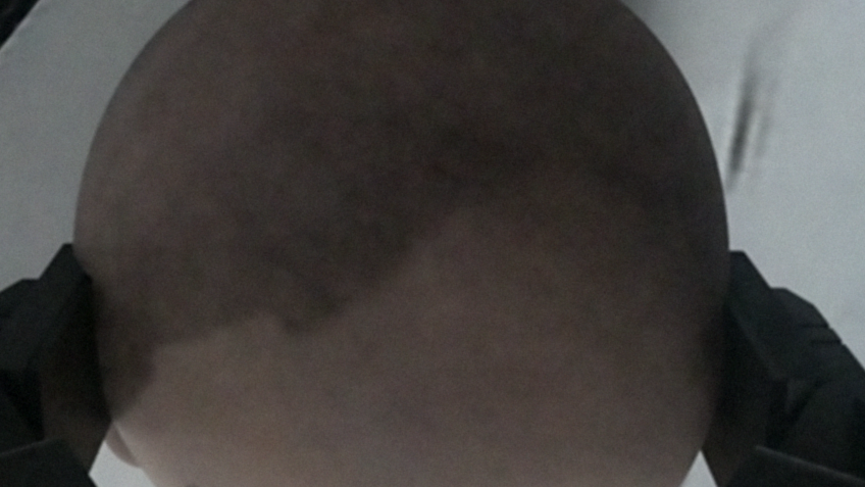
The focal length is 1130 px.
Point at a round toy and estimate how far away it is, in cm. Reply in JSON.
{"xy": [378, 339], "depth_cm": 11.9}
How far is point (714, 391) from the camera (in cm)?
13.1
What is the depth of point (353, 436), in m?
0.12
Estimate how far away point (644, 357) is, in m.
0.12
